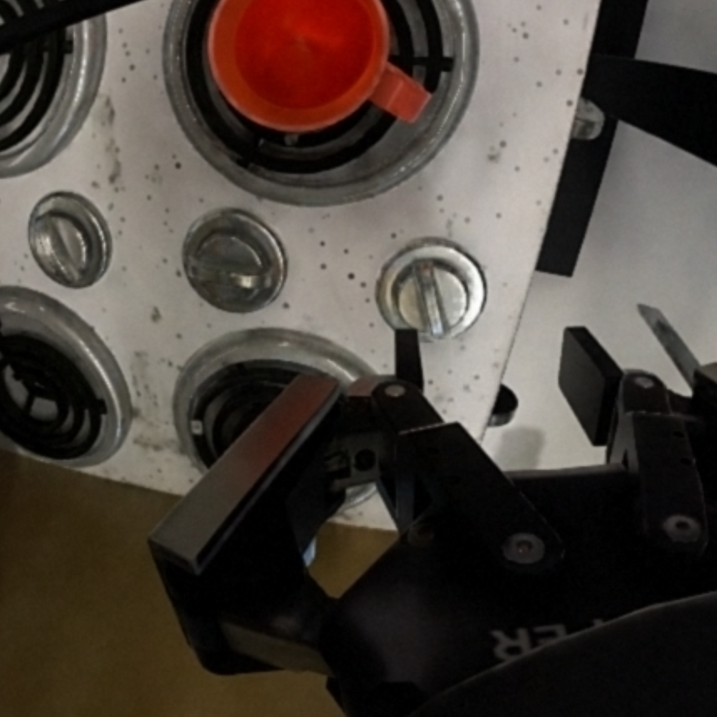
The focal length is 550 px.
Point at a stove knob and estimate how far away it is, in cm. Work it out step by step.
Position in the image: (430, 293)
Endpoints: (401, 279), (464, 316)
Span in the image = sqrt((464 - 401)^2 + (316 - 279)^2) = 73 px
Real span ≈ 3.5 cm
Distance = focal length * real span / span in the image = 550 * 3.5 / 73 = 26.4 cm
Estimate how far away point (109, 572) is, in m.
0.28
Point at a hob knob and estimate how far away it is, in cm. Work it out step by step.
Position in the image: (226, 263)
Endpoints: (206, 240), (256, 295)
Span in the image = sqrt((256 - 206)^2 + (295 - 240)^2) = 74 px
Real span ≈ 3.5 cm
Distance = focal length * real span / span in the image = 550 * 3.5 / 74 = 26.0 cm
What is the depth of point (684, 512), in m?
0.07
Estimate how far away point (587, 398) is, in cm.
14.6
